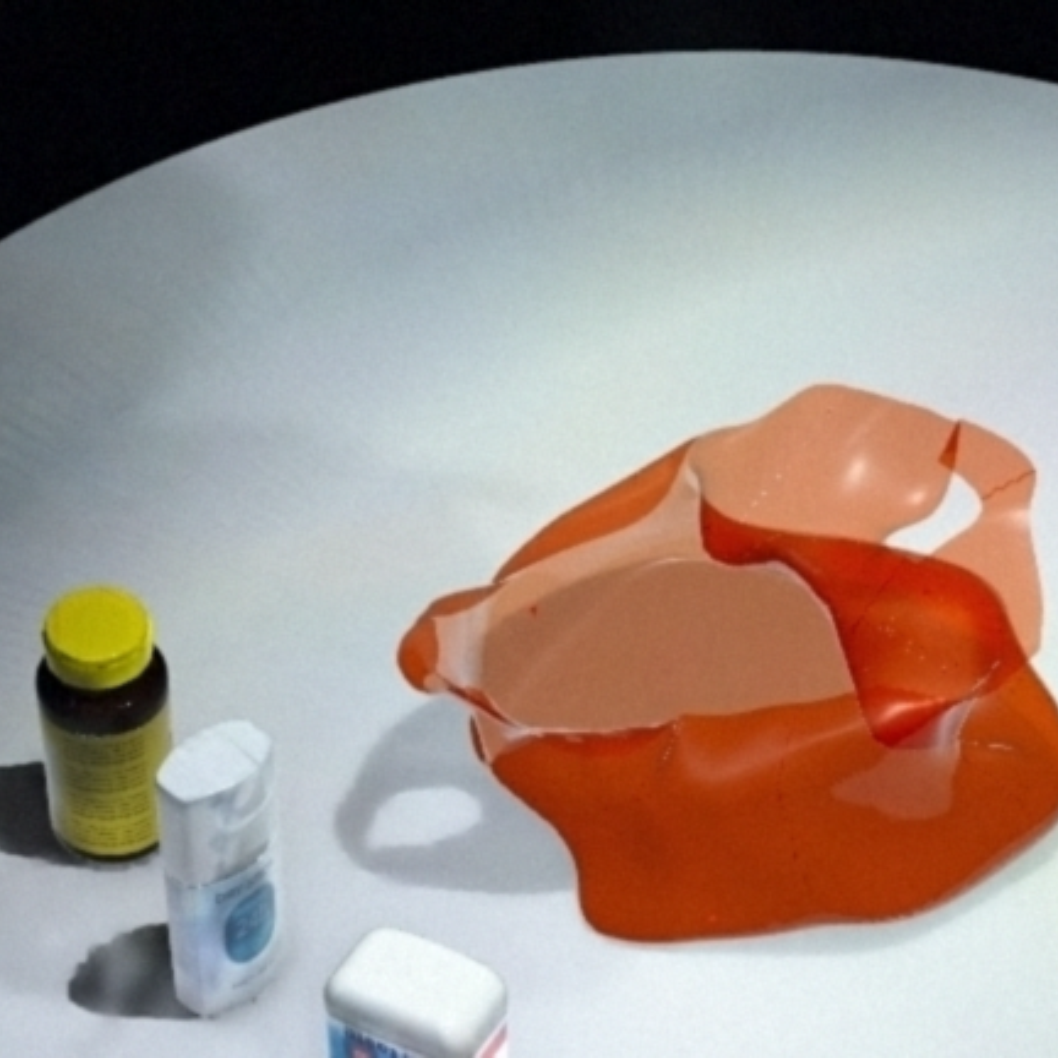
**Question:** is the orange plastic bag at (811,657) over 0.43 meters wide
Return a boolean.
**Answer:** false

